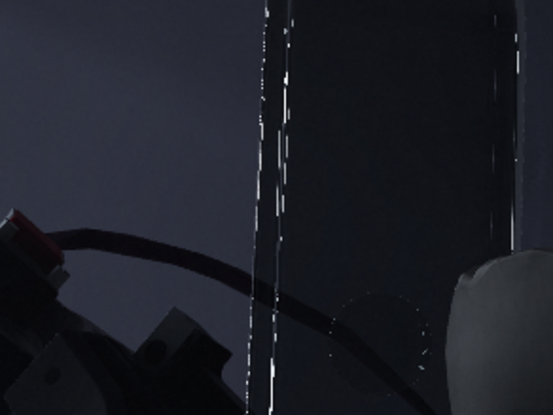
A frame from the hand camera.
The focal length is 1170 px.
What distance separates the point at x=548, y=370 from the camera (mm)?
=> Roughly 75 mm from the viewpoint.
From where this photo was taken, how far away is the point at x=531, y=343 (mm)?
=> It's roughly 79 mm from the lens.
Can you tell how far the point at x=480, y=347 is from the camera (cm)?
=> Roughly 9.1 cm.
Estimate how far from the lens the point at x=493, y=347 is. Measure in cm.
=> 8.8 cm, roughly.
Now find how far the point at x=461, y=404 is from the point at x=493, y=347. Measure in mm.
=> About 12 mm.
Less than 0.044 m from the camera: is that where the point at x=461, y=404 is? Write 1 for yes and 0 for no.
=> 0
